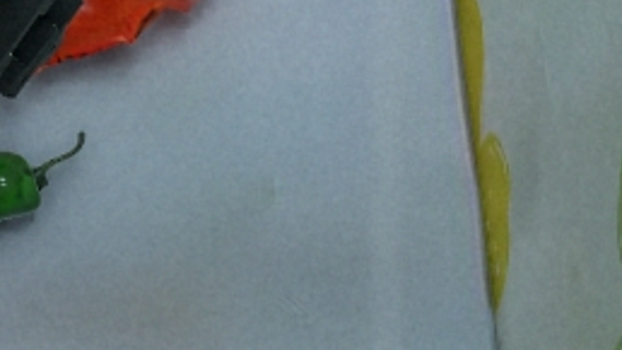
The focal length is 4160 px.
- Tell me if the point at <304, 150> is nearer to the camera than 4 m.
- yes
- Say the depth of the point at <425, 3>. No need to be exact.
- 2.4 m
- So is the point at <162, 278> further from the camera than 1 m, would you say?
- yes
- Distance from the point at <292, 138> to the point at <603, 49>? No need to be exact.
- 0.3 m
- Range to the point at <292, 138>? No need to be exact.
- 2.4 m
- Depth reading at the point at <603, 49>? No need to be exact.
- 2.2 m
- I want to know how far the point at <92, 133> is from the camera. No need to be exact.
- 2.4 m
